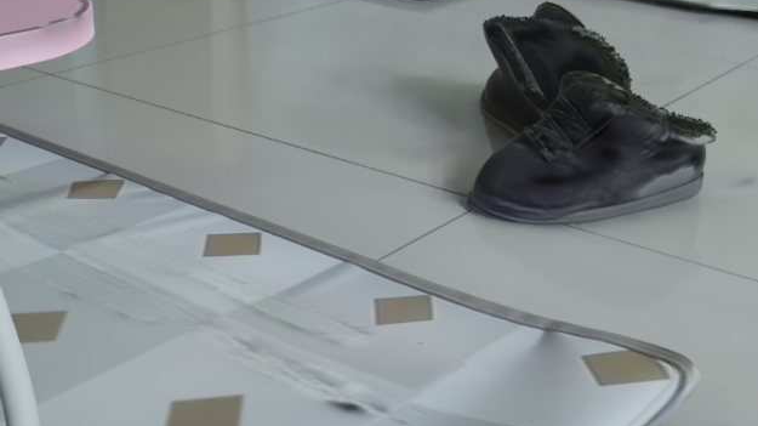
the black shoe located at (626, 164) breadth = 15.1 cm
